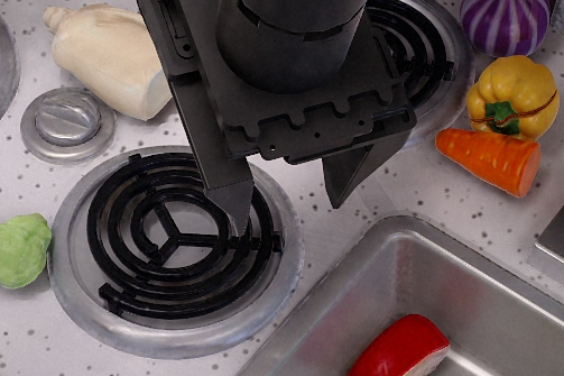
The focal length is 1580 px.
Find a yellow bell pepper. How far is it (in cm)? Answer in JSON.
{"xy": [508, 88], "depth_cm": 86.5}
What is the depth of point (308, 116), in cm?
65.9
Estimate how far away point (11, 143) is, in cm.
87.9
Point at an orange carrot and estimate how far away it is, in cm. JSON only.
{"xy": [518, 171], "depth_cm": 85.5}
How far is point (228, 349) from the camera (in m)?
0.81
